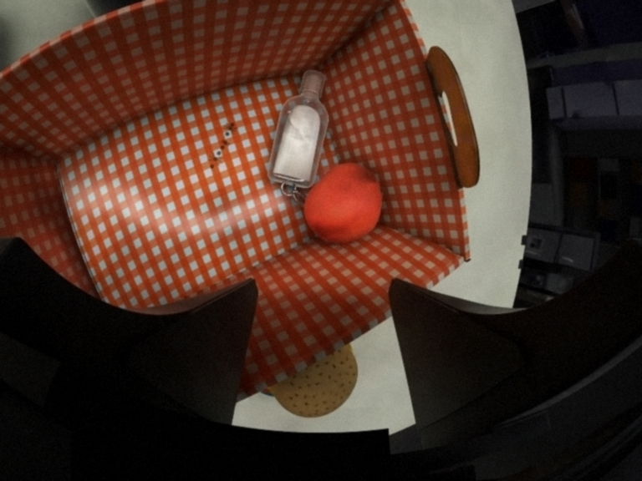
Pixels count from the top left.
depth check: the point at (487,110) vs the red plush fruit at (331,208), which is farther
the point at (487,110)
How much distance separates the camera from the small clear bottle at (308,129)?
18.0 cm
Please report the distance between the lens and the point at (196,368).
6.5 cm
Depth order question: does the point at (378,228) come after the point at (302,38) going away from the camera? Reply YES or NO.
YES
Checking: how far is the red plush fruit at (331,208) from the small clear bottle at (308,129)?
6.3 cm
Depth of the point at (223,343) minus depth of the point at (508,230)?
-28.3 cm
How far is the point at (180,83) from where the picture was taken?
13.4 cm
